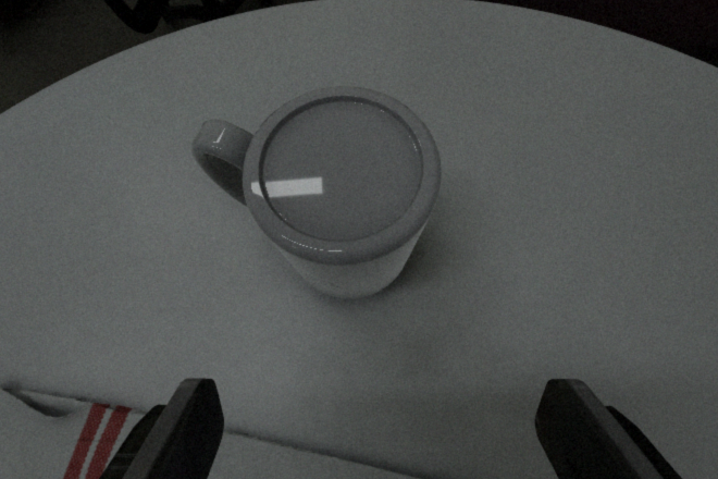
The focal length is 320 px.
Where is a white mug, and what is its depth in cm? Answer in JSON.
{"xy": [349, 187], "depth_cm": 12.6}
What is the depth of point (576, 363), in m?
0.19
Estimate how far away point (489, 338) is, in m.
0.20
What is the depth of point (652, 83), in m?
0.25
